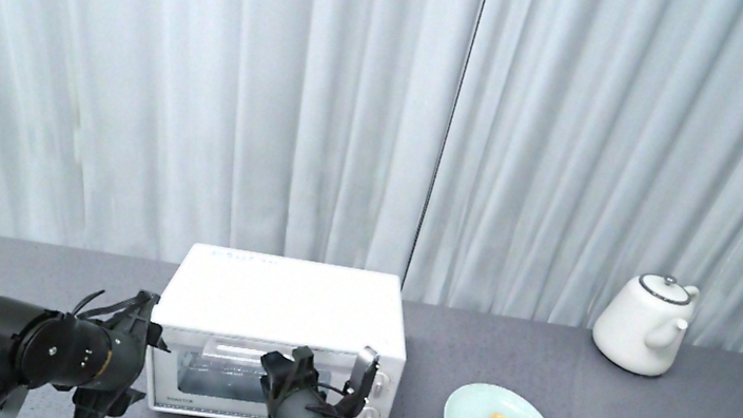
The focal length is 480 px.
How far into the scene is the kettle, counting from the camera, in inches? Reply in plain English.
About 40 in from the camera.
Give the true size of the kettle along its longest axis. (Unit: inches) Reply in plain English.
About 9 in, I think.
